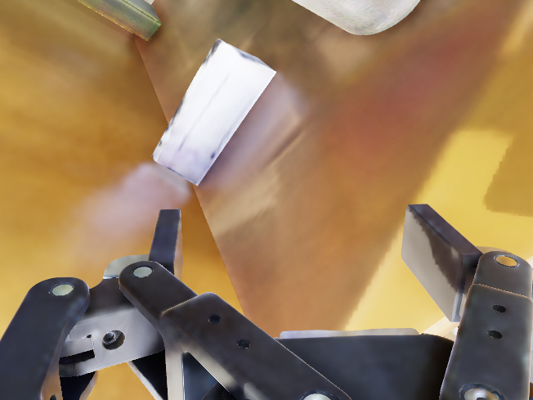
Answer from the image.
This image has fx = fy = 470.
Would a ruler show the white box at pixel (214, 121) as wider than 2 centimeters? Yes
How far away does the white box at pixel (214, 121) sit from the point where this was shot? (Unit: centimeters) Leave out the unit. 29.9
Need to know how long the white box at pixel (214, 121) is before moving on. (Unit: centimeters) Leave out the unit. 9.0
